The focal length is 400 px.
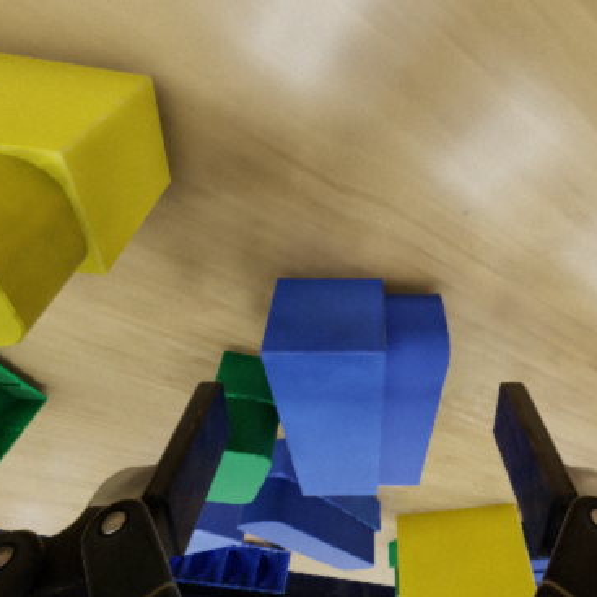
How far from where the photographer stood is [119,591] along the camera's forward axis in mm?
88

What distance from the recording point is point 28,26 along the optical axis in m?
0.09

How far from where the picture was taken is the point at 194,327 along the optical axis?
178mm

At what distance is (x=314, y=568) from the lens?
0.52 meters

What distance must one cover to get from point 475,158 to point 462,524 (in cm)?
31.4

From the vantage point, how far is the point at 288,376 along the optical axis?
0.448 feet

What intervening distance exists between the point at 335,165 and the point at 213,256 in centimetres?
5.6

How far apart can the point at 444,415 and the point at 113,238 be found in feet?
0.61

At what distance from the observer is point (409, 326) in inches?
5.00

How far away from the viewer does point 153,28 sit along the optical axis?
0.289 feet

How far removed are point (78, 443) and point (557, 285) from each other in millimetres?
277

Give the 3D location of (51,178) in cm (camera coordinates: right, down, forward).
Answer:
(-4.2, -2.4, 7.8)

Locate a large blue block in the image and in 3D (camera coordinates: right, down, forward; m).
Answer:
[353,420], at (0.025, 0.040, 0.156)

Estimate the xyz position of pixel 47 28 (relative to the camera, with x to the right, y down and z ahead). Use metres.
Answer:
(-0.055, -0.064, 0.093)

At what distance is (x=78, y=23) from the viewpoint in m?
0.09
